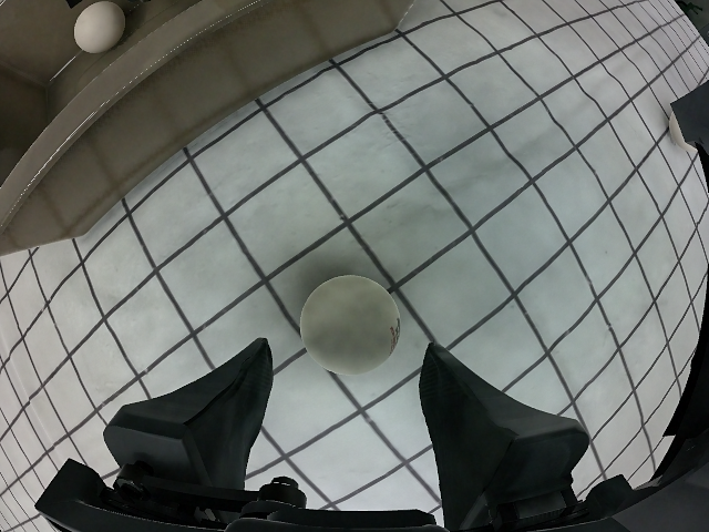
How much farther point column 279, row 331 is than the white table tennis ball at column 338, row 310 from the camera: 4 cm.
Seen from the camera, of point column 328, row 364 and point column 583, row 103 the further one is point column 583, row 103.
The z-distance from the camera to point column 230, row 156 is 15 cm.
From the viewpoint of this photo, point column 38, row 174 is 6 cm away.
